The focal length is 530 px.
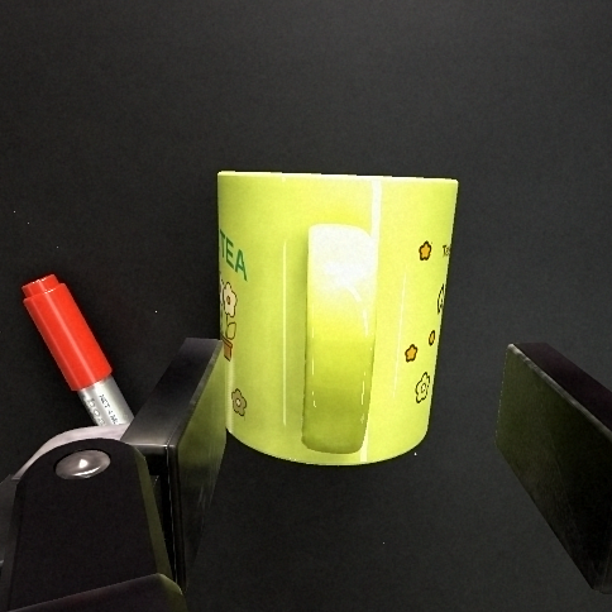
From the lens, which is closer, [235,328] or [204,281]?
[235,328]

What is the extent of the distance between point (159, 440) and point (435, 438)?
237mm

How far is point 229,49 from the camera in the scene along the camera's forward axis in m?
0.225

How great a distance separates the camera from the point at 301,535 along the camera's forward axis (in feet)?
0.907

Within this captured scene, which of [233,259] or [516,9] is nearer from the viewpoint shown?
[233,259]

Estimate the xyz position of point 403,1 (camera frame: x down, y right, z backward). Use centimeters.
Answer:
(-12.5, 4.0, -23.0)

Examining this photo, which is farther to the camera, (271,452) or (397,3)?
(397,3)

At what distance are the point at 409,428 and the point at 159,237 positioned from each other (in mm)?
134

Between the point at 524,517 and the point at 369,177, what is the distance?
0.229 metres

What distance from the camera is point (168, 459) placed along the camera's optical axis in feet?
0.194

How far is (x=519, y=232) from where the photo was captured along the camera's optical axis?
0.843 ft

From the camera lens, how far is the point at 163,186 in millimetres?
232

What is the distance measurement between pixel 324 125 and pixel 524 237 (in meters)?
0.108

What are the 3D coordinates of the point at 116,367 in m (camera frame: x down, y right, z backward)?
(0.029, -0.088, -0.245)

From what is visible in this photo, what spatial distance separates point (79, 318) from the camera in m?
0.226

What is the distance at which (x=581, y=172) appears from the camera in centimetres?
25.5

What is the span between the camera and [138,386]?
24.8cm
